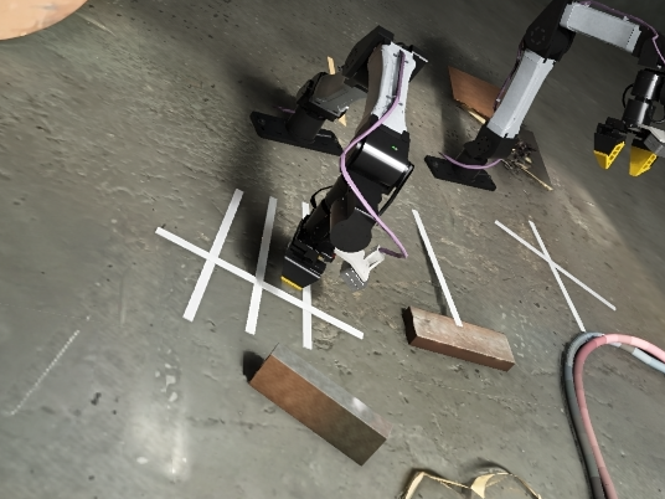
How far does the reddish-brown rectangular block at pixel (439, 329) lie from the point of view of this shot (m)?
1.44 metres
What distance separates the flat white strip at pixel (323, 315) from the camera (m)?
1.34 metres
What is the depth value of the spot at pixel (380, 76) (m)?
1.25 metres
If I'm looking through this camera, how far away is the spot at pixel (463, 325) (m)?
1.48 metres
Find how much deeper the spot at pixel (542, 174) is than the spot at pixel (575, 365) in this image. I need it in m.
0.63 metres
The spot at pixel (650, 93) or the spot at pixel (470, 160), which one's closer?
The spot at pixel (650, 93)
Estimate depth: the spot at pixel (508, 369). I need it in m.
1.50 metres
